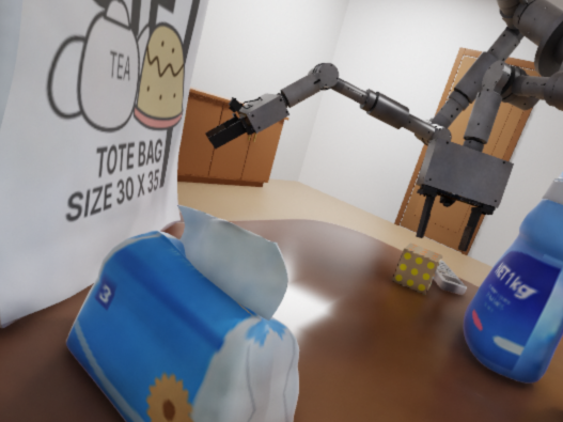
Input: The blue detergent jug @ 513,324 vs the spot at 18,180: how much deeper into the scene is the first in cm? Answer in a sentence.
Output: From the camera, the blue detergent jug @ 513,324 is more distant than the spot at 18,180 by 10.3 cm.
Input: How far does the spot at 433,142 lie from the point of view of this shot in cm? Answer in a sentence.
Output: From where the picture was taken, the spot at 433,142 is about 72.4 cm away.
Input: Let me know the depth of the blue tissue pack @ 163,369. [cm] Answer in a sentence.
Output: The camera sees the blue tissue pack @ 163,369 at a depth of 22.3 cm.
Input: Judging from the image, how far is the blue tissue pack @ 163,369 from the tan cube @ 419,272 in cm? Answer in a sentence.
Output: The actual distance between the blue tissue pack @ 163,369 and the tan cube @ 419,272 is close to 44.3 cm.
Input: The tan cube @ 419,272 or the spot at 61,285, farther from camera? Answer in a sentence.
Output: Of the tan cube @ 419,272 and the spot at 61,285, the more remote from the camera is the tan cube @ 419,272.
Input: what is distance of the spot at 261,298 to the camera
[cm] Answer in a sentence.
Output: The distance from the camera to the spot at 261,298 is 22.4 cm.
